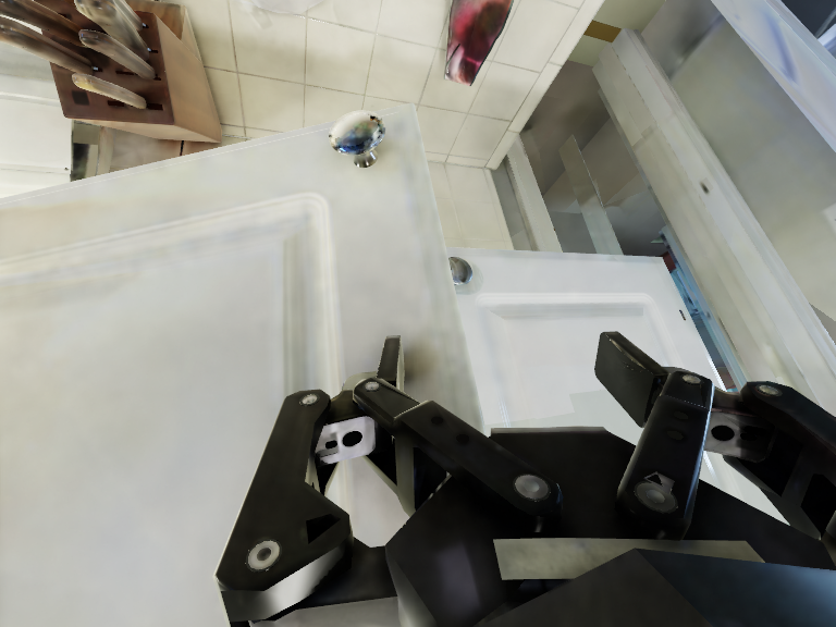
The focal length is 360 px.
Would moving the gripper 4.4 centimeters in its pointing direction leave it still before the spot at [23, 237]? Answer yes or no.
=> yes
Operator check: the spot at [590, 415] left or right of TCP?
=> right
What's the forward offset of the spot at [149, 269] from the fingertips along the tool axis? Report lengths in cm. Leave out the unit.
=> 4.5
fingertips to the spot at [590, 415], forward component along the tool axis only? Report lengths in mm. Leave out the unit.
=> 140
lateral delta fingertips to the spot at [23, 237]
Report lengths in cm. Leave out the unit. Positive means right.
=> -28.3
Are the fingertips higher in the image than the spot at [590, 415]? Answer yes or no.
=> yes
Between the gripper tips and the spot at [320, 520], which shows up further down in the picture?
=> the spot at [320, 520]
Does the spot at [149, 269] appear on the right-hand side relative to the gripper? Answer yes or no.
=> no
